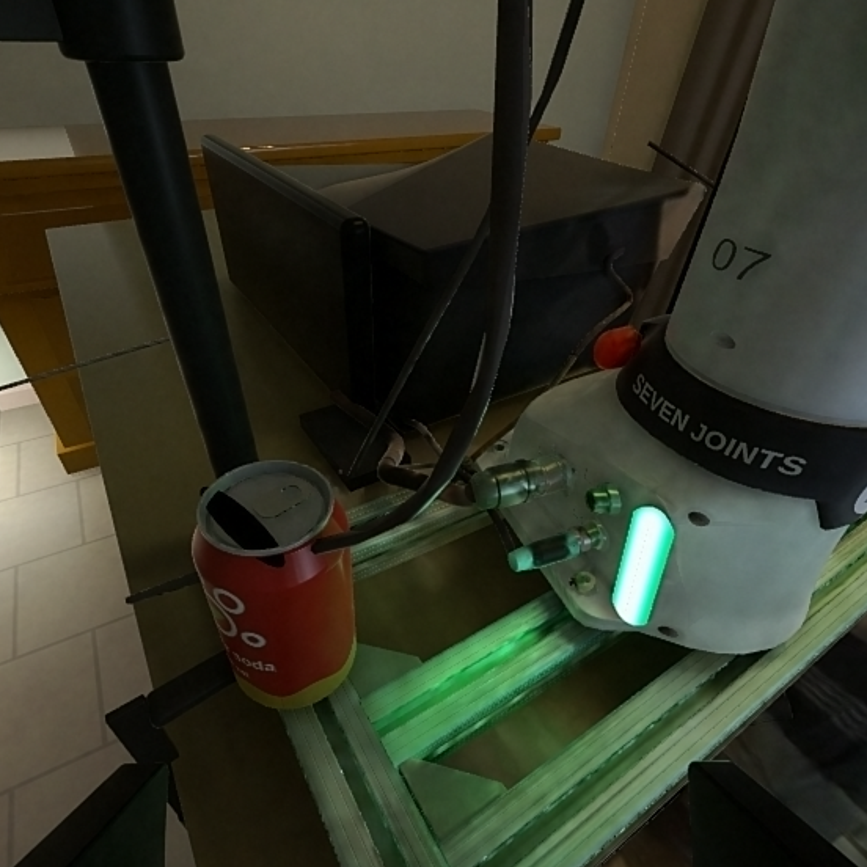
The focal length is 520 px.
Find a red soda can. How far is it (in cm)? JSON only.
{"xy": [274, 530], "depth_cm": 20.1}
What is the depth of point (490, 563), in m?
0.387
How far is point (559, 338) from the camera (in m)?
0.534
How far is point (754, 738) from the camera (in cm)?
68.3
